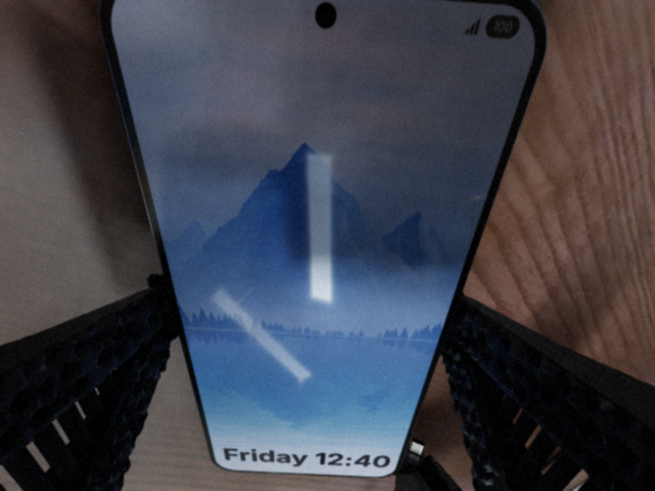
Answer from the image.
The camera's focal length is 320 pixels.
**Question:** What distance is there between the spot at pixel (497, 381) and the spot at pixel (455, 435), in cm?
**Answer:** 22.9 centimetres

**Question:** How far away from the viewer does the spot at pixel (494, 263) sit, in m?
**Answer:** That's 0.157 metres.

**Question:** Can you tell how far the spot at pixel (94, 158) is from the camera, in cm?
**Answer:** Estimated at 8.1 centimetres.

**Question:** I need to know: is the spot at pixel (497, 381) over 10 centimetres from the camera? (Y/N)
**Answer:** N

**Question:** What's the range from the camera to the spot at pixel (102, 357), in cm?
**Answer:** Approximately 6.4 centimetres.

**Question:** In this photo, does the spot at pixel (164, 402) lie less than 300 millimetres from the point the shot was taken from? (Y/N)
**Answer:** Y

